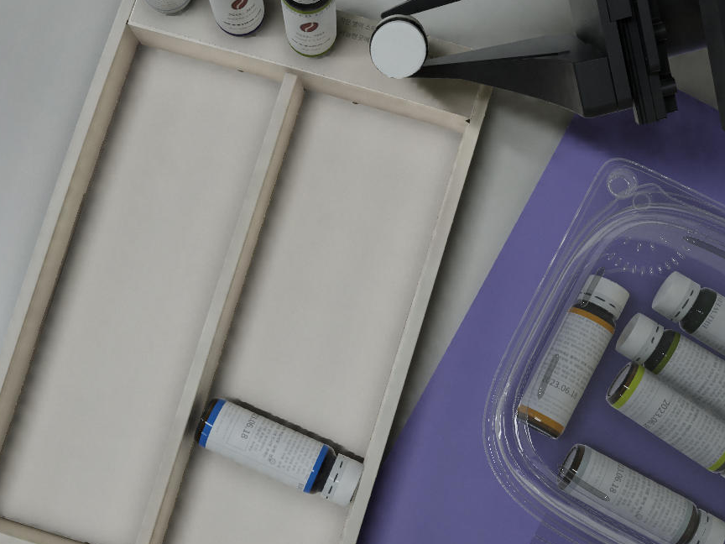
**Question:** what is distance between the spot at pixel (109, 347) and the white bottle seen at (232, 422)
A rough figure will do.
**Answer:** 3 inches

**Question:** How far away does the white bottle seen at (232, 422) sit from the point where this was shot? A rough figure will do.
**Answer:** 19 inches

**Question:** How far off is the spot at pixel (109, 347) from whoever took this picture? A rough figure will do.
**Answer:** 20 inches

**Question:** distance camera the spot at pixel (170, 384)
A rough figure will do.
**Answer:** 20 inches

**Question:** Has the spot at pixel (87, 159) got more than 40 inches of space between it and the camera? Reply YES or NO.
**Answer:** NO

